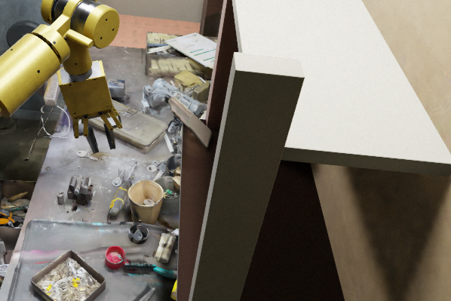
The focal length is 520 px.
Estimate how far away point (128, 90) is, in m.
1.459
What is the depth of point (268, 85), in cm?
36.1
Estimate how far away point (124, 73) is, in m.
1.523
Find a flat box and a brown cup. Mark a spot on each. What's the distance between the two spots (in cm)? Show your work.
Flat box: pixel (151, 132), depth: about 126.7 cm
Brown cup: pixel (148, 216), depth: about 104.8 cm
Gap in the image plane: about 17.9 cm
Depth gap = 126.7 - 104.8 = 21.9 cm
Total distance = sqrt(gap in the image plane^2 + depth gap^2) = sqrt(17.9^2 + 21.9^2) = 28.3 cm
